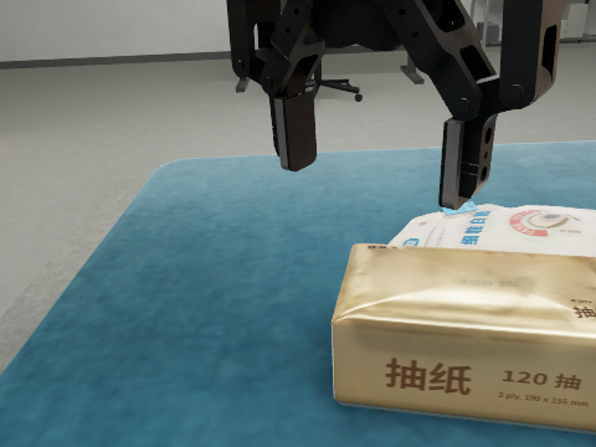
nearer the camera, point [407, 229] or the gold tissue pack at [390, 350]:
the gold tissue pack at [390, 350]
distance camera to point [546, 260]:
30.6cm
point [462, 392] depth:
27.7cm
point [298, 11] distance to camera:
20.8cm
